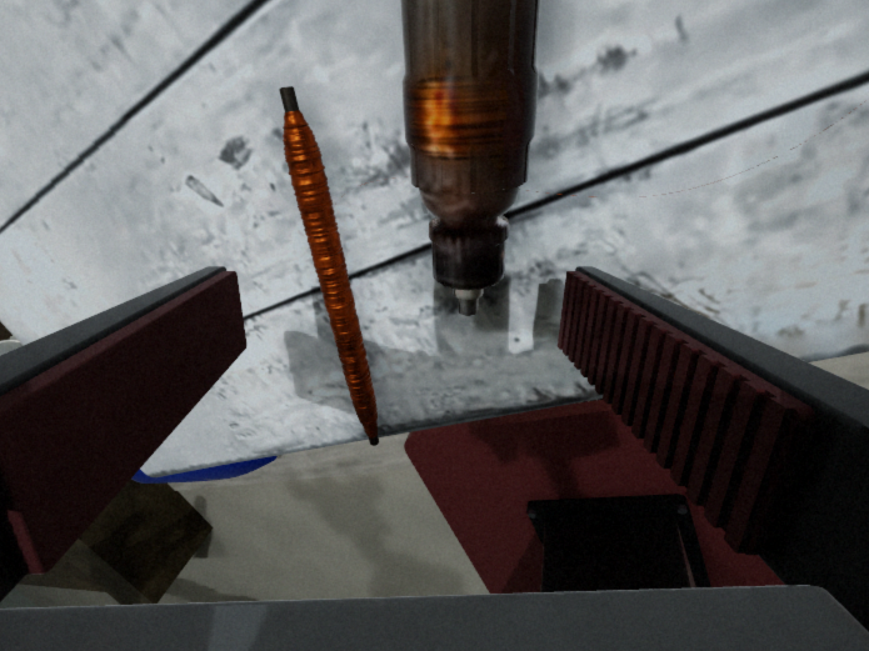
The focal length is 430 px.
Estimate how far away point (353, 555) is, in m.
0.88
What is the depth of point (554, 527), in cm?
55.4
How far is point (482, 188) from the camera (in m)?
0.11
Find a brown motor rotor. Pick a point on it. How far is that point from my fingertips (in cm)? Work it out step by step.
Where the fingertips would meet: at (403, 295), depth ≈ 12.6 cm
Brown motor rotor: at (472, 68), depth ≈ 9.7 cm
Ahead = object depth - fingertip depth = 9.7 - 12.6 = -2.9 cm
Right of the fingertips ≈ 1.7 cm
Down from the fingertips ≈ -5.0 cm
Straight-line distance = sqrt(ahead^2 + right^2 + down^2) = sqrt((-2.9)^2 + 1.7^2 + (-5.0)^2) = 6.0 cm
